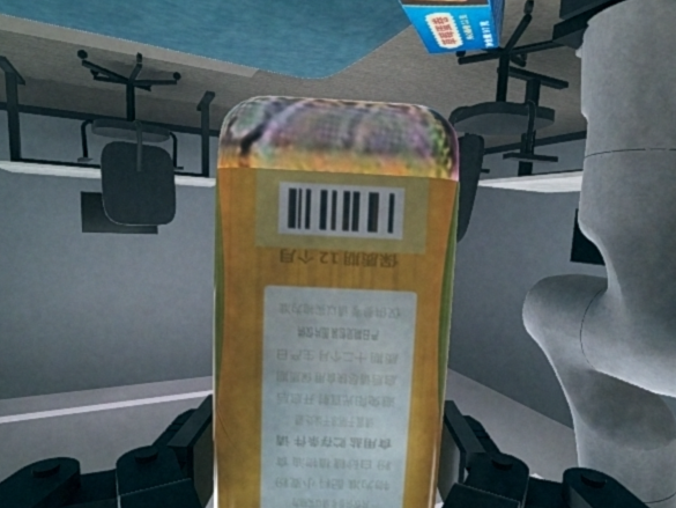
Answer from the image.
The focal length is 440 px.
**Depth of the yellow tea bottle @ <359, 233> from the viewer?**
0.097 m

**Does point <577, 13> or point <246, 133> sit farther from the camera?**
Point <577, 13>

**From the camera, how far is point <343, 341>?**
0.098 m

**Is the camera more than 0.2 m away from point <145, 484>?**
No

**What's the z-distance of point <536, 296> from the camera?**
0.559 m

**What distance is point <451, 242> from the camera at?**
0.100 m

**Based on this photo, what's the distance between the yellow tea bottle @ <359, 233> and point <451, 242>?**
0.022 m

